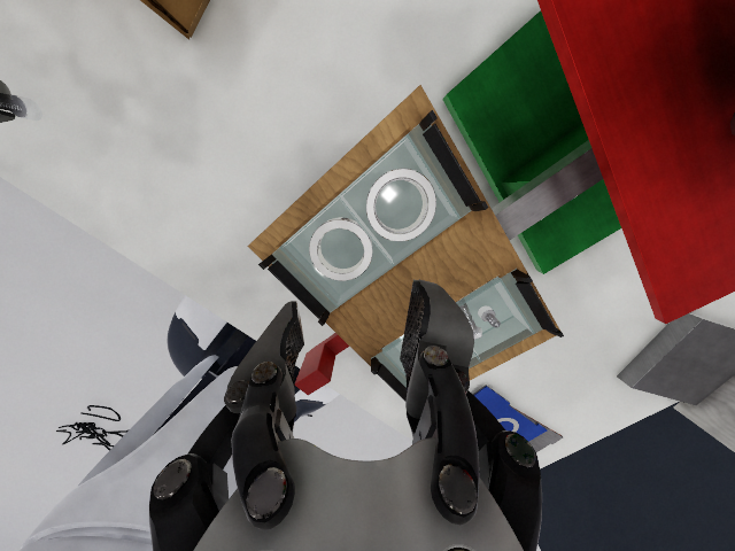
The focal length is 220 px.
Compute the depth of the transparent blister tray at 515,321 in camera coordinates.

Roughly 0.21 m from the viewpoint.

How far into the scene is the surface at 543,409, counting from the camera?

Somewhere near 0.33 m.

How much distance separates the camera from the flat rectangular panel at 552,437?

Maybe 0.35 m.

Say the depth of the surface at 343,106.

It's about 0.19 m away.

